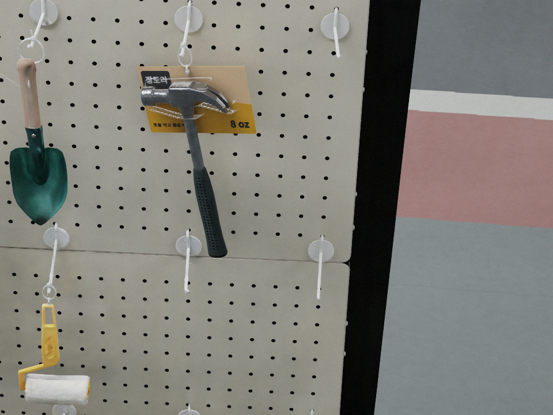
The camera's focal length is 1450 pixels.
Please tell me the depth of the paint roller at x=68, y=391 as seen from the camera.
1.89 m
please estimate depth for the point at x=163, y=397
2.02 m
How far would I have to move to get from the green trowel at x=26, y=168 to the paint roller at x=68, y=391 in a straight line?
0.32 m
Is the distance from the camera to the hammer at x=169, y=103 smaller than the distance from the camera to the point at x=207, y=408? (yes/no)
Yes
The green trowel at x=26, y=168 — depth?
1.75 m
